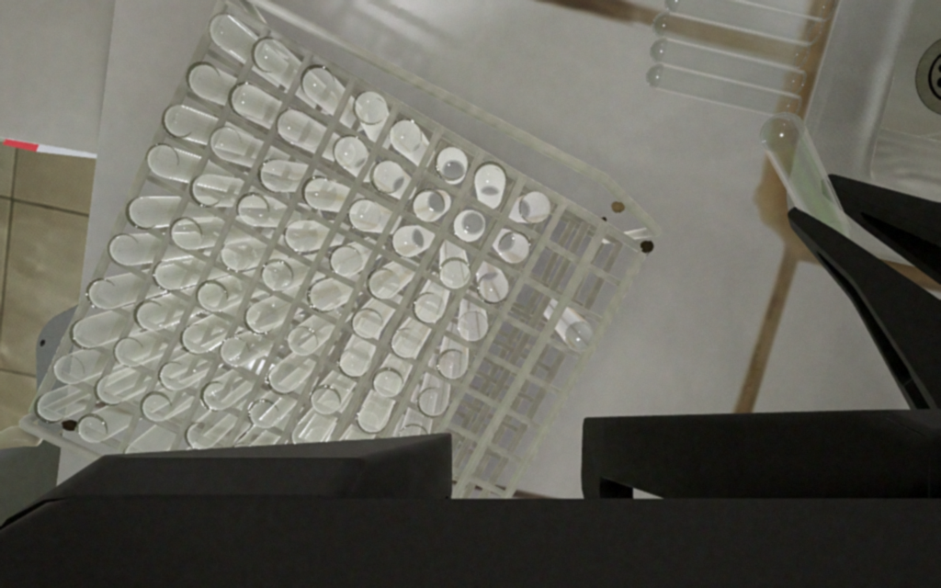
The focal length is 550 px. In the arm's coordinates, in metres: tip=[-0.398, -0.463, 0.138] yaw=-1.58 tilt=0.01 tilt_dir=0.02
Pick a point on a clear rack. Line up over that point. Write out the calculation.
Clear rack: pixel (228, 387)
Going straight down, the gripper lands at: (488, 311)
Gap right in the image ≈ -0.100 m
Gap up in the image ≈ -0.015 m
Image right, in the arm's axes = (cos(yaw), sin(yaw)) = (cos(-1.58), sin(-1.58)) = (-0.009, -1.000)
Image up, in the arm's axes = (-sin(yaw), cos(yaw)) = (1.000, -0.009)
Move = gap right * image right + gap up * image up = -0.100 * (-0.009, -1.000) + (-0.015) * (1.000, -0.009) = (-0.014, 0.100) m
New position = tip + move = (-0.398, -0.463) + (-0.014, 0.100) = (-0.412, -0.363) m
Distance to move = sqrt((-0.014)^2 + 0.100^2) = 0.101 m
Lined up before the move (within 0.02 m)? 0.101 >= 0.02, so no
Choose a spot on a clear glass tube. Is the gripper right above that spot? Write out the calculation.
Clear glass tube: pixel (810, 184)
Going straight down, the gripper lands at: (488, 311)
Gap right in the image ≈ 0.092 m
Gap up in the image ≈ 0.057 m
Image right, in the arm's axes = (cos(yaw), sin(yaw)) = (cos(-1.58), sin(-1.58)) = (-0.009, -1.000)
Image up, in the arm's axes = (-sin(yaw), cos(yaw)) = (1.000, -0.009)
Move = gap right * image right + gap up * image up = 0.092 * (-0.009, -1.000) + 0.057 * (1.000, -0.009) = (0.056, -0.093) m
New position = tip + move = (-0.398, -0.463) + (0.056, -0.093) = (-0.342, -0.556) m
Distance to move = sqrt(0.056^2 + (-0.093)^2) = 0.109 m
Lined up (within 0.02 m)? 0.109 >= 0.02, so no
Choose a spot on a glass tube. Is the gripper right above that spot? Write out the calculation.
Glass tube: pixel (734, 68)
Going straight down, the gripper lands at: (488, 311)
Gap right in the image ≈ 0.113 m
Gap up in the image ≈ 0.115 m
Image right, in the arm's axes = (cos(yaw), sin(yaw)) = (cos(-1.58), sin(-1.58)) = (-0.009, -1.000)
Image up, in the arm's axes = (-sin(yaw), cos(yaw)) = (1.000, -0.009)
Move = gap right * image right + gap up * image up = 0.113 * (-0.009, -1.000) + 0.115 * (1.000, -0.009) = (0.114, -0.114) m
New position = tip + move = (-0.398, -0.463) + (0.114, -0.114) = (-0.284, -0.577) m
Distance to move = sqrt(0.114^2 + (-0.114)^2) = 0.161 m
Lined up (within 0.02 m)? 0.161 >= 0.02, so no
